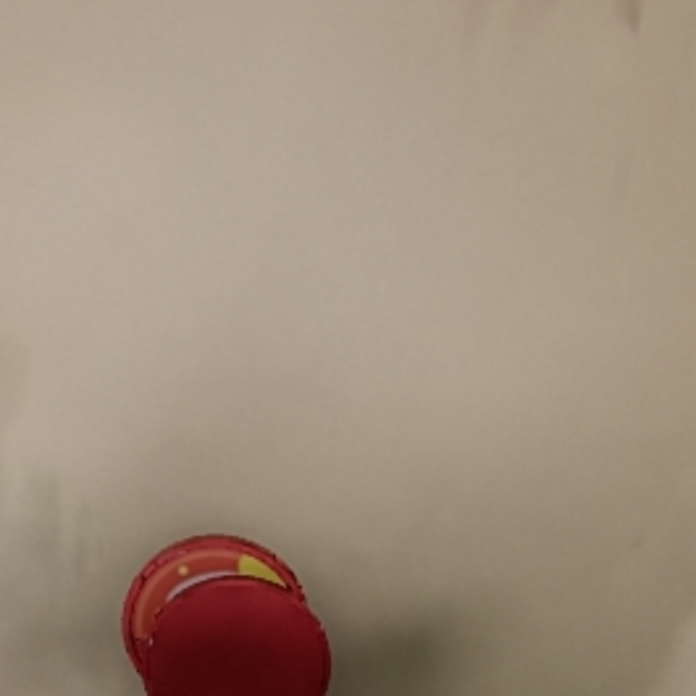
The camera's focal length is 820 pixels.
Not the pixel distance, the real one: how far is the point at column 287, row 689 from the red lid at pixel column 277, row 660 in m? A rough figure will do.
0.01 m.

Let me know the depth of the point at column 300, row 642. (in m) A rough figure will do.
0.20 m.

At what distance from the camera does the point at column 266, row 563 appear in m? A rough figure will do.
0.20 m.

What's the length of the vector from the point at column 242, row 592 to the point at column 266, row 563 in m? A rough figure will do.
0.01 m.

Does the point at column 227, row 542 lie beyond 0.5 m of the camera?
Nope.

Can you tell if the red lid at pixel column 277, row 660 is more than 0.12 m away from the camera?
Yep.

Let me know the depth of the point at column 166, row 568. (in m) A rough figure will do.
0.20 m.

